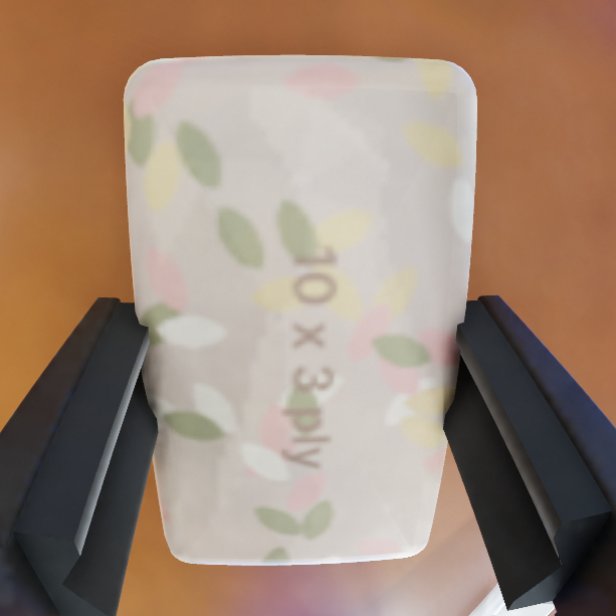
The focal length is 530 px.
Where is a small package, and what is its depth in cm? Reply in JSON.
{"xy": [306, 345], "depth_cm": 8.9}
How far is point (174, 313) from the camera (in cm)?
8.8
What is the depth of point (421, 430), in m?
0.093
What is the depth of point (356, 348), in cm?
8.9
